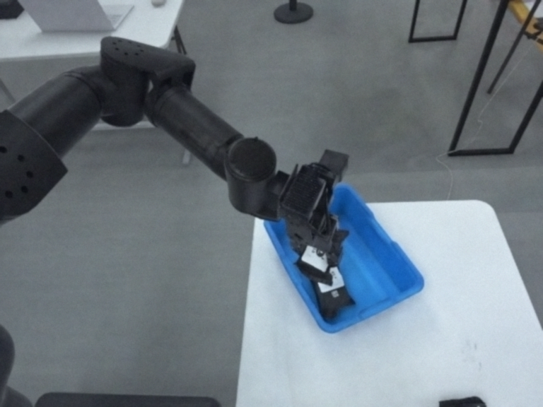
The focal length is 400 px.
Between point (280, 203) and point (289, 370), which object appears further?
point (289, 370)

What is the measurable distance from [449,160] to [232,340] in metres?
1.44

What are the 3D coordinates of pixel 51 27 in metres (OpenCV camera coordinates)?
(-1.004, -0.801, 1.822)

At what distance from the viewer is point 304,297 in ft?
2.64

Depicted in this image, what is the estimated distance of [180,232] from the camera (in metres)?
1.98

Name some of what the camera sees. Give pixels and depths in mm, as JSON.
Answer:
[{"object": "high desk", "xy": [502, 11], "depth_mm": 1534}]

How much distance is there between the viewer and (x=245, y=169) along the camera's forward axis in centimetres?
55.4

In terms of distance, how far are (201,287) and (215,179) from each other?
65.3 centimetres

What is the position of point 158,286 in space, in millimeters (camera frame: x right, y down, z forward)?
(-507, 373, 1797)

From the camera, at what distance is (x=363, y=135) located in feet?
7.54

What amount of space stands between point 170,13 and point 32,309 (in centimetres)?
147.9

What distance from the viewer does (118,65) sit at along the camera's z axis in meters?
0.58

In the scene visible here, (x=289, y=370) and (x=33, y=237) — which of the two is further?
(x=33, y=237)

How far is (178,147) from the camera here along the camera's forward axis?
2375 mm

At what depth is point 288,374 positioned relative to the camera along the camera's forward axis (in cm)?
78.9

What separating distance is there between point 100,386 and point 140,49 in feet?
4.61

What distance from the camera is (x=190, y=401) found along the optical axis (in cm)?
124.2

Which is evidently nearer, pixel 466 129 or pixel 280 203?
pixel 280 203
